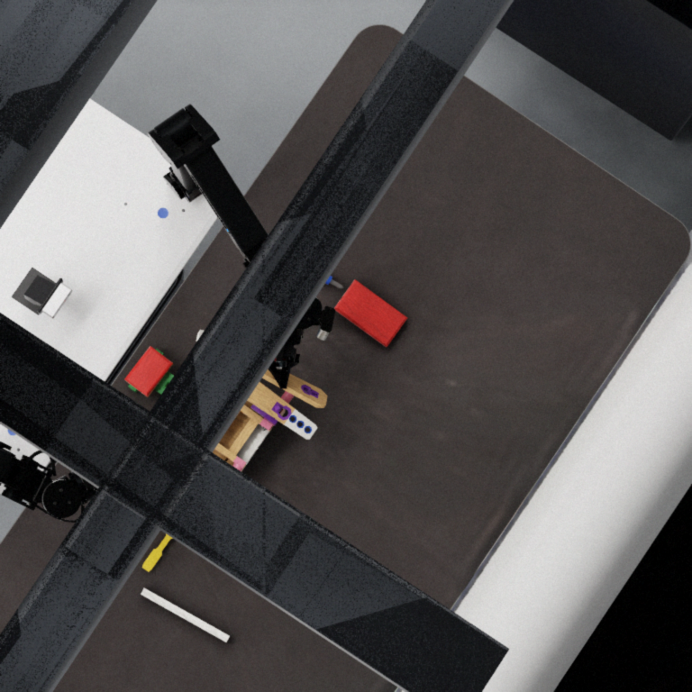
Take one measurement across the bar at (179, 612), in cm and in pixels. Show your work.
Real size ~ 17.1 cm
Edge pixels: (142, 591), (227, 639)
Size in the image = sqrt((227 - 142)**2 + (639 - 591)**2) = 98 px
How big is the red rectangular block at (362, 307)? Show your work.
Real size ~ 11.7 cm
Edge pixels: (344, 294), (397, 333)
Size in the image = sqrt((397 - 344)**2 + (333 - 294)**2) = 66 px
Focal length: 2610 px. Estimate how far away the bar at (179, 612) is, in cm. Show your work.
Depth = focal length * real size / size in the image = 2610 * 17.1 / 98 = 455.4 cm
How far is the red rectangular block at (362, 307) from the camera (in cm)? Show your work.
Depth = focal length * real size / size in the image = 2610 * 11.7 / 66 = 462.7 cm
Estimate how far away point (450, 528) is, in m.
4.606
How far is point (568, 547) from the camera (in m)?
3.156
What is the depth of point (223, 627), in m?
4.572
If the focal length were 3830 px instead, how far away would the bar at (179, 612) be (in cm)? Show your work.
Depth = focal length * real size / size in the image = 3830 * 17.1 / 98 = 668.3 cm
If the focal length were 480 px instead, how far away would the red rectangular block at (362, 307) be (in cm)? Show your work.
Depth = focal length * real size / size in the image = 480 * 11.7 / 66 = 85.1 cm
